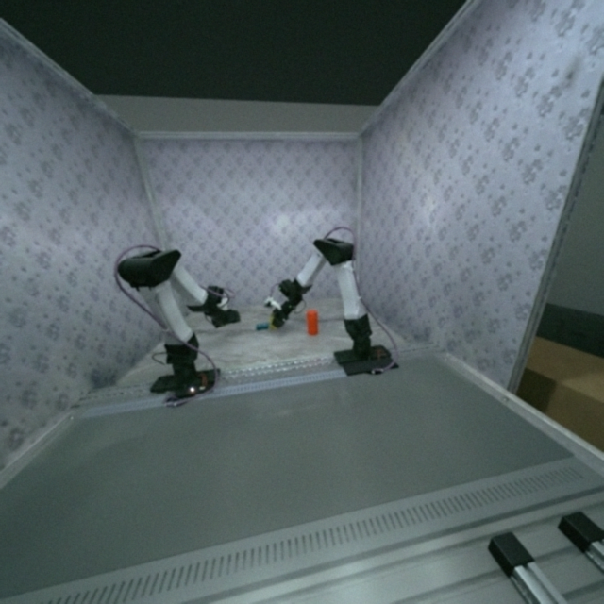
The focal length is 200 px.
Camera-to-spot at (306, 354) range?
=> roughly 79.0 cm
Measure the spot at (347, 171) to the spot at (356, 220), straight line.
=> roughly 30.4 cm
what is distance of the spot at (393, 254) to the camera
=> roughly 103.0 cm
Depth to the spot at (347, 171), please.
=> roughly 127.9 cm
Say the depth of the spot at (175, 188).
=> roughly 115.8 cm
